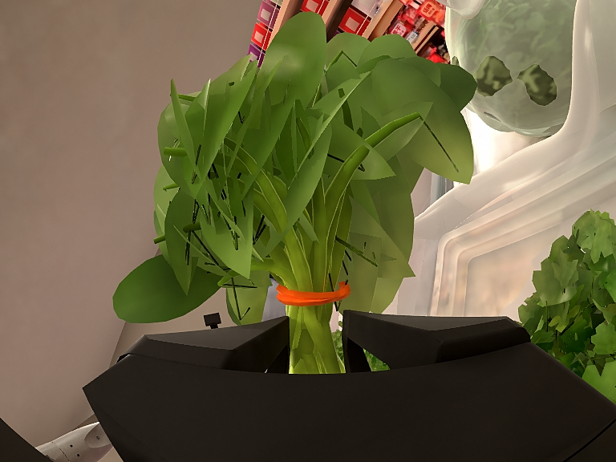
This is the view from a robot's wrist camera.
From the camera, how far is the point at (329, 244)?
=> That's 0.100 meters.
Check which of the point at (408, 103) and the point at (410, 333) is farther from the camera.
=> The point at (408, 103), it's more distant.
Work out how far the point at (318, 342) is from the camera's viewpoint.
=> About 0.099 meters.
